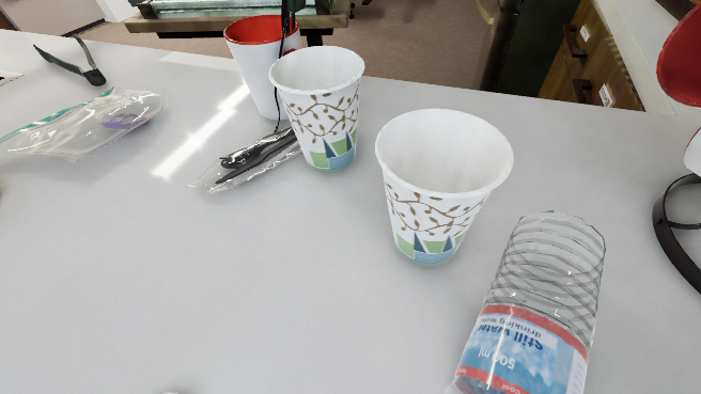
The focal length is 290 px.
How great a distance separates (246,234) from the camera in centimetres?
29.3

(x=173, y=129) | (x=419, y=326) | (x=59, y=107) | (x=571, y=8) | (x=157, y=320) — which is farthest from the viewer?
(x=571, y=8)

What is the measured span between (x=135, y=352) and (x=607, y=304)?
1.206 feet

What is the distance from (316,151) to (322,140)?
18mm

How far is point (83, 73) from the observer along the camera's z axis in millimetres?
500

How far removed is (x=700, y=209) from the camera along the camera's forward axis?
0.27 meters

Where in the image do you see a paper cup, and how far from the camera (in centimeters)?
(304, 76), 31.4 centimeters

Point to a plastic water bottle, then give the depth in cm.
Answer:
(542,288), 17.0 cm

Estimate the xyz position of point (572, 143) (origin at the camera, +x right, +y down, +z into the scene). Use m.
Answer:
(0.275, -0.066, 0.341)

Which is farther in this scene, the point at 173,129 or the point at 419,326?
the point at 173,129

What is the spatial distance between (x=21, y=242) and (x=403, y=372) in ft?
1.26

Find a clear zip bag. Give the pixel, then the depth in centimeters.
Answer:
(64, 139), 38.8 centimeters

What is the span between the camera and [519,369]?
145mm

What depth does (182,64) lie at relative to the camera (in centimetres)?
55.6

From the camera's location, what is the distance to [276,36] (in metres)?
0.40

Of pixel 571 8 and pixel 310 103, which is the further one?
pixel 571 8

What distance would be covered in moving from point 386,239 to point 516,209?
13.8cm

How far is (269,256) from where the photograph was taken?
27.4 centimetres

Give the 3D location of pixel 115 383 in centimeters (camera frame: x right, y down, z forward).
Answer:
(-16.5, 13.3, 21.7)

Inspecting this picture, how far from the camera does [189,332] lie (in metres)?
0.24
